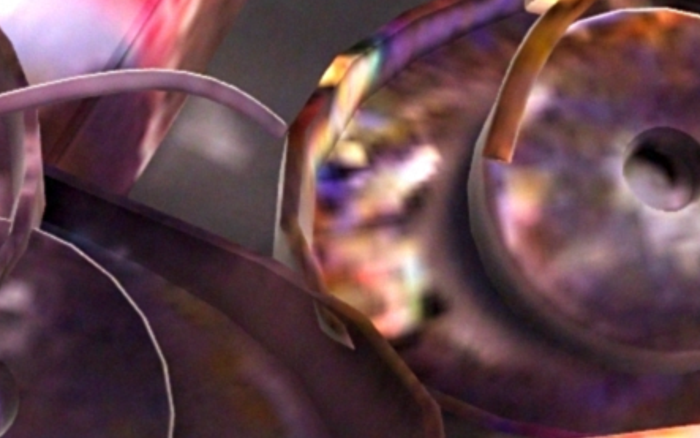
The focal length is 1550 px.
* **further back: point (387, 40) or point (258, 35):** point (258, 35)
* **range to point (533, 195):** 7.3 inches
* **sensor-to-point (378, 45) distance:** 7.6 inches
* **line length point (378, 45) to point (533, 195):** 1.1 inches
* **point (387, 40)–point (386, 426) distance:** 1.9 inches
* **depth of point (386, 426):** 7.0 inches
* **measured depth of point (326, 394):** 7.3 inches
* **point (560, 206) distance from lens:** 7.3 inches
